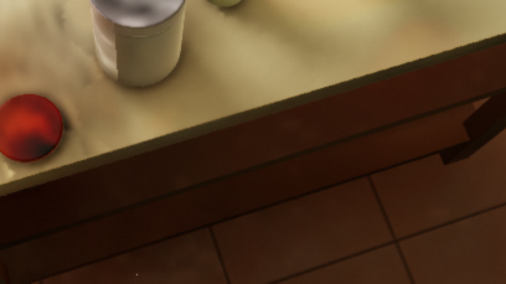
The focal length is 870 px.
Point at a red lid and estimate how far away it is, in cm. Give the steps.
Position in the image: (20, 132)
Edges: (27, 94), (27, 163)
Size in the image = 163 - 94 = 69 px
Physical size ≈ 7.4 cm
Distance from the camera = focal length · physical size / size in the image = 870 · 7.4 / 69 = 93.3 cm
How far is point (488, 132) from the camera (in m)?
1.65
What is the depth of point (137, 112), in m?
0.91
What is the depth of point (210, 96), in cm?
92.3
